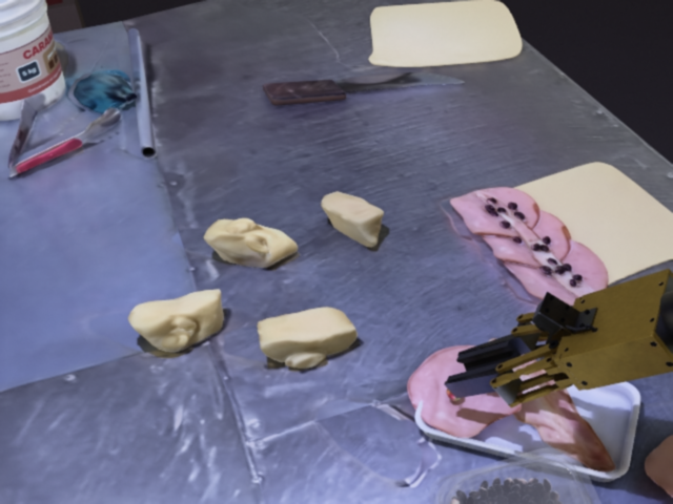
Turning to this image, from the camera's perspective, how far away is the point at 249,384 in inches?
35.67

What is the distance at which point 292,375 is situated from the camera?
0.91 m

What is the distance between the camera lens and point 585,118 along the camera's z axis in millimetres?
1267

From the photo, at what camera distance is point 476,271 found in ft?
3.34

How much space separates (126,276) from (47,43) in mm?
564

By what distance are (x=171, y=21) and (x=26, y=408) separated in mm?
1023

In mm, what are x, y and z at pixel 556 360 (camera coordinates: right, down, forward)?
(188, 93, 677)

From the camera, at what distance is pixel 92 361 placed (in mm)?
954

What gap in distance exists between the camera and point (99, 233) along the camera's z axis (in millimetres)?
1143

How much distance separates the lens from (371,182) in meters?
1.18

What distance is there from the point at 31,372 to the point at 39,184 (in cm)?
40.8

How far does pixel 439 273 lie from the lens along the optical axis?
1.02m

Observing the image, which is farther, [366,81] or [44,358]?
[366,81]

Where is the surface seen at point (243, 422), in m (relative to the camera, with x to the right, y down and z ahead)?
(-0.102, 0.187, 0.866)

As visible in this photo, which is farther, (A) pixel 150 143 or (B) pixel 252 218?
(A) pixel 150 143

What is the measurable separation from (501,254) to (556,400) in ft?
0.76

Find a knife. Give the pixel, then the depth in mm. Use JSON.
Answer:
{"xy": [378, 82], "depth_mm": 1395}

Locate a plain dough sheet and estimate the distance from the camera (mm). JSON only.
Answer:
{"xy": [495, 29], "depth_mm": 1518}

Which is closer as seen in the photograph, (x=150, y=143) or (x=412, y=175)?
(x=412, y=175)
